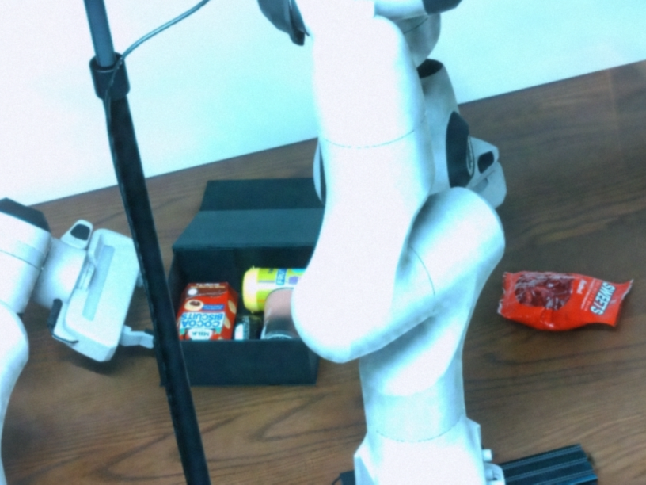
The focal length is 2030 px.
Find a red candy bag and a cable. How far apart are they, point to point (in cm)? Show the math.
Red candy bag: pixel (561, 293), depth ≈ 258.4 cm
Cable: pixel (185, 13), depth ≈ 185.1 cm
Gap across the image ≈ 51.7 cm
Depth gap = 258.4 - 185.1 = 73.3 cm
Total distance = sqrt(gap across the image^2 + depth gap^2) = sqrt(51.7^2 + 73.3^2) = 89.7 cm
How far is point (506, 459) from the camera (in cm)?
241.3
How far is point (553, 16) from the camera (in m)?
3.01
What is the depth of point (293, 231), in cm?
270.2
